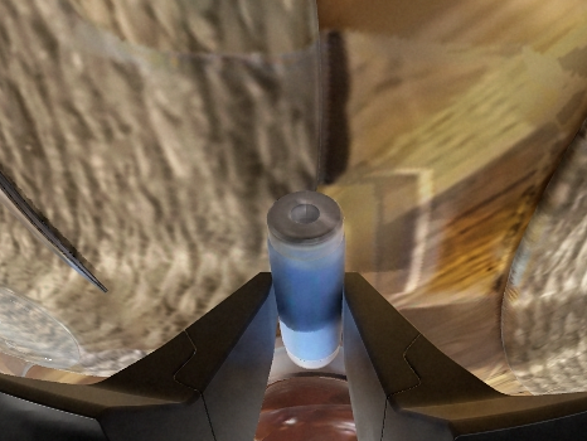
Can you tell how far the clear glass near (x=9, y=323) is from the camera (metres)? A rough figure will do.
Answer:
It's roughly 0.16 metres from the lens.
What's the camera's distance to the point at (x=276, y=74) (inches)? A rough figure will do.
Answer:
About 3 inches from the camera.
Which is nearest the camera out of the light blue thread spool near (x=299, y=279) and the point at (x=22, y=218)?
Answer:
I'd say the light blue thread spool near (x=299, y=279).
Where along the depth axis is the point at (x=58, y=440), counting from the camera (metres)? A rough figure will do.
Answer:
Depth: 0.04 metres.
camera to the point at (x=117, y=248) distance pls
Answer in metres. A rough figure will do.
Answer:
It's 0.13 metres away.
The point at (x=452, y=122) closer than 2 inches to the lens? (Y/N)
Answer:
N
